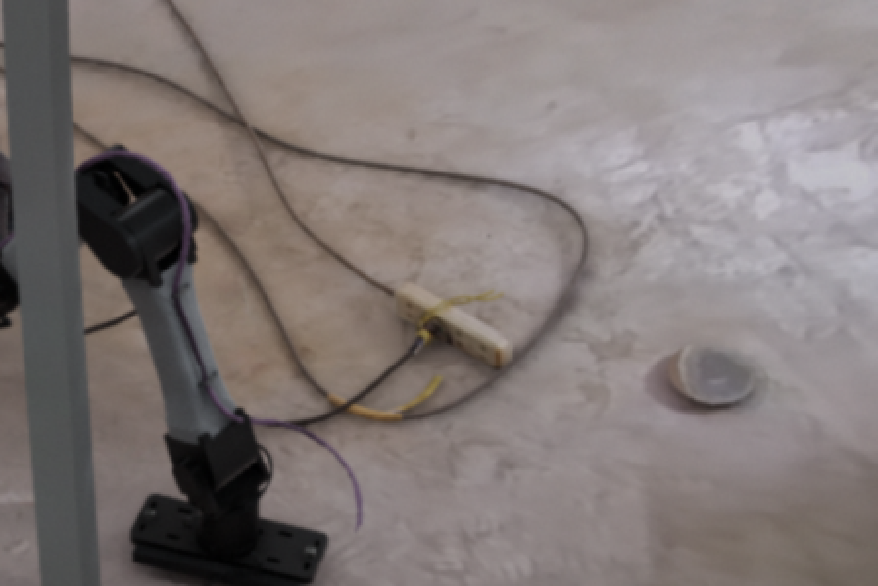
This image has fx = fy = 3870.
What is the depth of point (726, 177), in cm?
453.9
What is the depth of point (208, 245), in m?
4.46
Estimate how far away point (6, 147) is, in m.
4.60
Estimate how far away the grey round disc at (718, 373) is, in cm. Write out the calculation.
Physical size ≈ 9.4 cm
Endpoints: (668, 373), (754, 373)
Size in the image = 754 − 668 = 86 px
Depth = focal length × physical size / size in the image = 3870 × 9.4 / 86 = 423.0 cm
